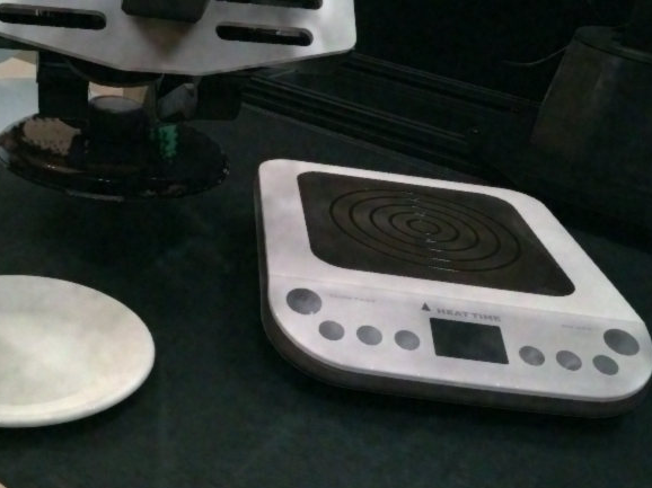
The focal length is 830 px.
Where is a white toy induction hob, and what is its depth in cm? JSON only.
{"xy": [429, 321], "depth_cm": 31.7}
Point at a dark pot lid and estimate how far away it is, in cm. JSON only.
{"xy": [85, 169], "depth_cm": 36.0}
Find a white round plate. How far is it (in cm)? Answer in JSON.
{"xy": [10, 347], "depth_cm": 31.0}
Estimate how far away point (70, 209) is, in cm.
43.5
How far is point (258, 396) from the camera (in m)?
0.31
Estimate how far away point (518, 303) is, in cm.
33.2
